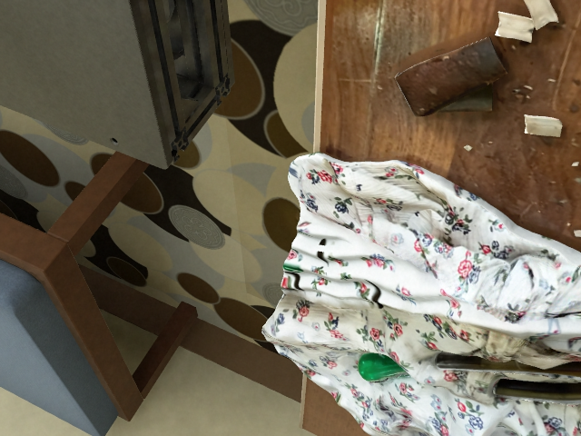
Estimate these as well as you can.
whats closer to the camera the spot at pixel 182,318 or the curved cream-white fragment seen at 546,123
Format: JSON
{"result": "curved cream-white fragment seen at 546,123"}

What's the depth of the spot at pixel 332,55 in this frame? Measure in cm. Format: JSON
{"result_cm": 38.2}

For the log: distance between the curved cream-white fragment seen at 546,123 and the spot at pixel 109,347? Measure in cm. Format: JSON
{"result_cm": 137.2}

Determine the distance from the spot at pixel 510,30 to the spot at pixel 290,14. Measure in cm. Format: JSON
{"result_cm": 71.4}

